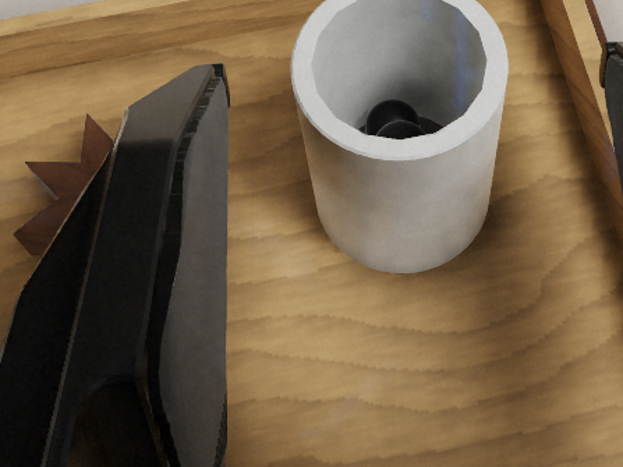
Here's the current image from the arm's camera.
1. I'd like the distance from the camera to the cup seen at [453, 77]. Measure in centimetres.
13.3 cm
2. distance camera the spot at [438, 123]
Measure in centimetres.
14.6 cm
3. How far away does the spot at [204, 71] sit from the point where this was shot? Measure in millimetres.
118 mm
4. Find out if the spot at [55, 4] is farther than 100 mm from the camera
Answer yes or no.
yes
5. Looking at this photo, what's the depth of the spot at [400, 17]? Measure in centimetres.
12.6 cm
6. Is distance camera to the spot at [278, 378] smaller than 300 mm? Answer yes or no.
yes
